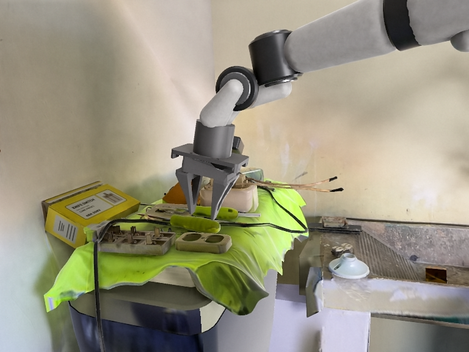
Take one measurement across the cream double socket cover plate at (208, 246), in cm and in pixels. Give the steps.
True size ≈ 8.8 cm
Edge pixels: (175, 241), (231, 245)
Apparent size = sqrt((231 - 175)^2 + (245 - 241)^2) = 56 px
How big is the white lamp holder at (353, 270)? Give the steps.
True size ≈ 10.2 cm
Edge pixels: (328, 265), (367, 265)
Apparent size = 367 - 328 = 39 px
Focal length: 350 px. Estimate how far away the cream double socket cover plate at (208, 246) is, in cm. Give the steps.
Distance from the camera = focal length * true size / apparent size = 350 * 8.8 / 56 = 55.0 cm
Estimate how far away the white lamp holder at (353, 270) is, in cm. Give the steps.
Distance from the camera = focal length * true size / apparent size = 350 * 10.2 / 39 = 91.5 cm
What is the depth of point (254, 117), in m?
1.388
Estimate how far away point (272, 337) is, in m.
1.136
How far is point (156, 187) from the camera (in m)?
1.025
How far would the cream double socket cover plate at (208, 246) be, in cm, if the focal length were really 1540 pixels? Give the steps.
Distance from the camera = focal length * true size / apparent size = 1540 * 8.8 / 56 = 242.0 cm
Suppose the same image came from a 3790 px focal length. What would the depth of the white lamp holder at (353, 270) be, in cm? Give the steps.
Distance from the camera = focal length * true size / apparent size = 3790 * 10.2 / 39 = 991.2 cm
